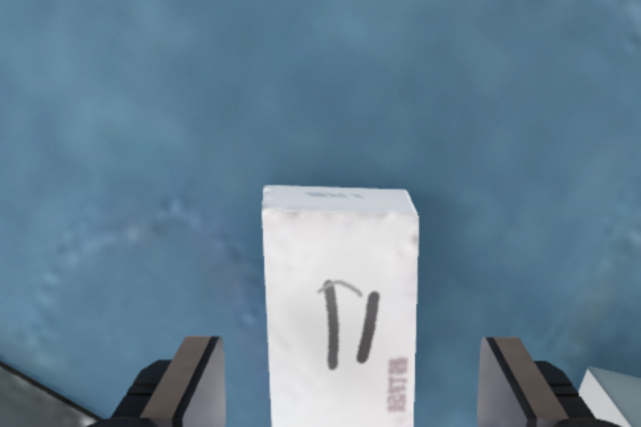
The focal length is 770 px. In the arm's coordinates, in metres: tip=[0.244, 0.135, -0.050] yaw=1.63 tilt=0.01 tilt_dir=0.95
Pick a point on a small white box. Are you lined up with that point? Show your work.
Small white box: pixel (316, 295)
Going straight down, the gripper lands at: (349, 330)
Offset right in the picture ≈ -0.008 m
Offset up in the picture ≈ 0.008 m
Picture right, in the arm's axes = (cos(yaw), sin(yaw)) = (cos(1.63), sin(1.63)) = (-0.059, 0.998)
Picture up, in the arm's axes = (-sin(yaw), cos(yaw)) = (-0.998, -0.059)
Move = offset right × picture right + offset up × picture up = -0.008 × (-0.059, 0.998) + 0.008 × (-0.998, -0.059) = (-0.008, -0.008) m
Target = tip + move = (0.244, 0.135) + (-0.008, -0.008) = (0.236, 0.127) m
Distance to move = √((-0.008)² + (-0.008)²) = 0.011 m
Lined up (within 0.02 m)? 0.011 < 0.02, so yes
